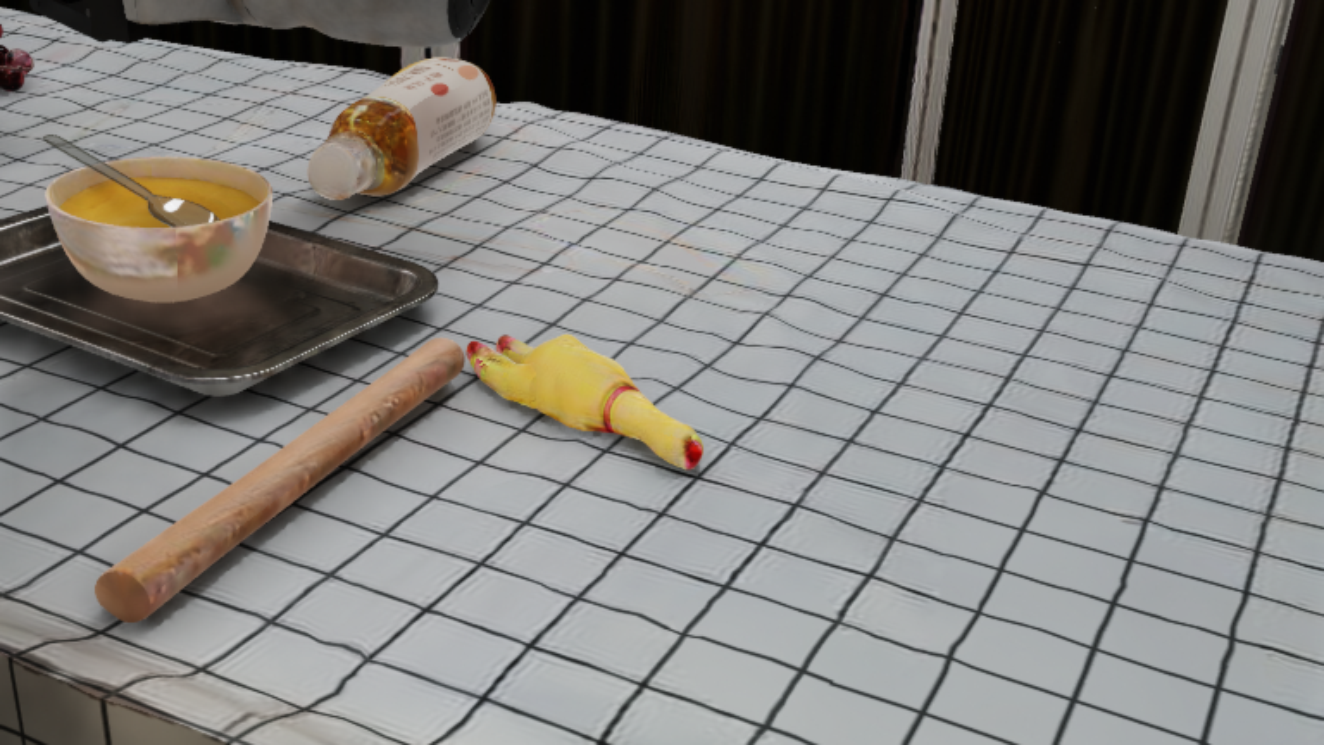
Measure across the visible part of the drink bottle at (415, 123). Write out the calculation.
Actual span: about 6.1 cm
Edge pixels: (387, 81), (439, 159)
Span in the image = sqrt((439 - 387)^2 + (159 - 81)^2) = 94 px
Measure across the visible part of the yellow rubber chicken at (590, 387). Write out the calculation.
Actual span: about 3.9 cm
Edge pixels: (573, 427), (605, 355)
Span in the image = sqrt((605 - 573)^2 + (427 - 355)^2) = 79 px
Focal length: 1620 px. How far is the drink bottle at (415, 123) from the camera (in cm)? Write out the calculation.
Distance from the camera = focal length * actual span / span in the image = 1620 * 6.1 / 94 = 105.1 cm
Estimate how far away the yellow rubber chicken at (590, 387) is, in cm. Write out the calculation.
Distance from the camera = focal length * actual span / span in the image = 1620 * 3.9 / 79 = 80.0 cm
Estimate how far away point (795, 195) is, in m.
1.110
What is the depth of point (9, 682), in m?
0.593
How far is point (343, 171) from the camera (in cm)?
100.1
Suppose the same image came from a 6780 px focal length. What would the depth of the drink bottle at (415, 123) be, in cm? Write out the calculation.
Distance from the camera = focal length * actual span / span in the image = 6780 * 6.1 / 94 = 440.0 cm
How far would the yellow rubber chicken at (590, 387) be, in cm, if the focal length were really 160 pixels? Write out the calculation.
Distance from the camera = focal length * actual span / span in the image = 160 * 3.9 / 79 = 7.9 cm
